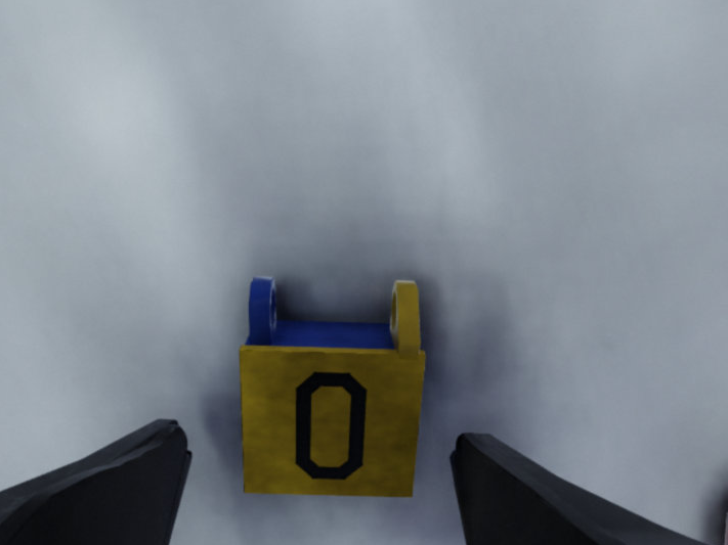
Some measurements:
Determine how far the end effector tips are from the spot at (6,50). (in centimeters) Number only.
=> 11.5
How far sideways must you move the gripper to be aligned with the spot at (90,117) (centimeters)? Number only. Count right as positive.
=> -5.7
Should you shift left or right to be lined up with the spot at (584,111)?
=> right
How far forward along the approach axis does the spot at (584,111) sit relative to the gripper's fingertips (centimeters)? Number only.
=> 4.9
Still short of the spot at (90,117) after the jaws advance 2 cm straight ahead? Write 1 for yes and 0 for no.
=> 1
